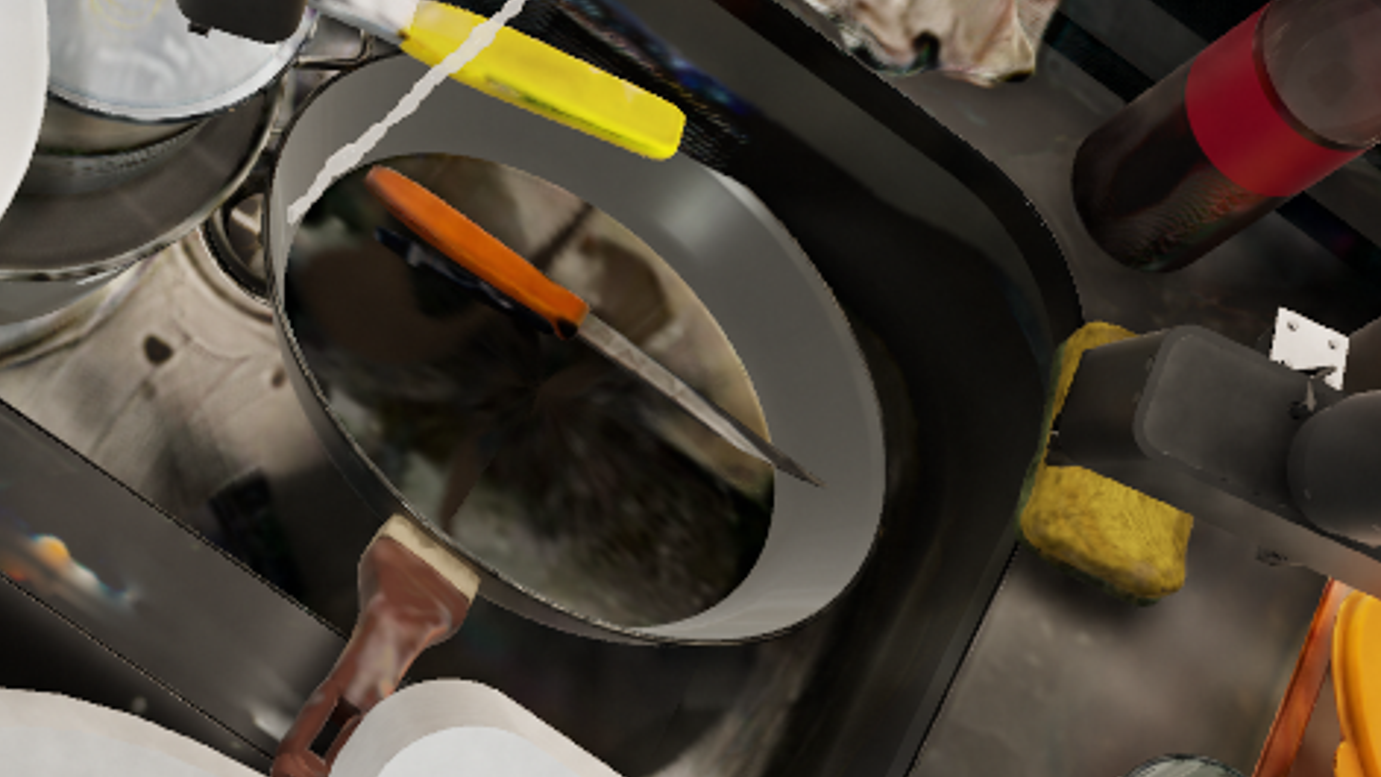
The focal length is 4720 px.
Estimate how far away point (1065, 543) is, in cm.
169.5
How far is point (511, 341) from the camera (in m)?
1.792
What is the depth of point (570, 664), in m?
1.797
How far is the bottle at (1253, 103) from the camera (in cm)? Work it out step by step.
True span ≈ 6.2 cm
Opposite edges: (1214, 44), (1309, 187)
Span in pixels = sqrt((1309 - 1214)^2 + (187 - 44)^2) = 172 px
Distance = focal length * true span / span in pixels = 4720 * 6.2 / 172 = 170.1 cm
